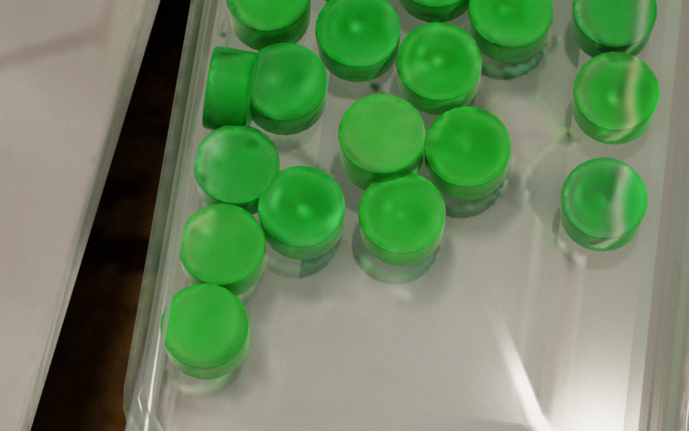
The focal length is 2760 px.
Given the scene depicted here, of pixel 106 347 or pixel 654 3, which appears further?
pixel 106 347

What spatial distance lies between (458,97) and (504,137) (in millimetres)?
14

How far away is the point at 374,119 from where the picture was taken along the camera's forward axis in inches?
23.59

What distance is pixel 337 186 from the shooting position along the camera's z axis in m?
0.598

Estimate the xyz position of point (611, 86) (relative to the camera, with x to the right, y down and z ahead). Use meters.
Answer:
(0.059, -0.028, 0.608)

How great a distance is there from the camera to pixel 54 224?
1.915 ft

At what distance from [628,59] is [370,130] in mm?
60

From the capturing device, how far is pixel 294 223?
1.957ft

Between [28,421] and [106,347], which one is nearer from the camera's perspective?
[28,421]

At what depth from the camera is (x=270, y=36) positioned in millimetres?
611

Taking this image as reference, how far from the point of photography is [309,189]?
23.59 inches

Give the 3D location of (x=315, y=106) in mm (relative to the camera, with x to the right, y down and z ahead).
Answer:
(-6, -24, 605)

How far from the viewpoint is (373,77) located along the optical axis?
616 millimetres

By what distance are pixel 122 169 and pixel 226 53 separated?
0.370 meters

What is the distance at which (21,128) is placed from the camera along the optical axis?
1.941 ft

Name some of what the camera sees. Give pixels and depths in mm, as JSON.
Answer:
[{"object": "green cylinder", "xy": [378, 122], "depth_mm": 599}]

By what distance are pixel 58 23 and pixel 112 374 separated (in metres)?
0.356
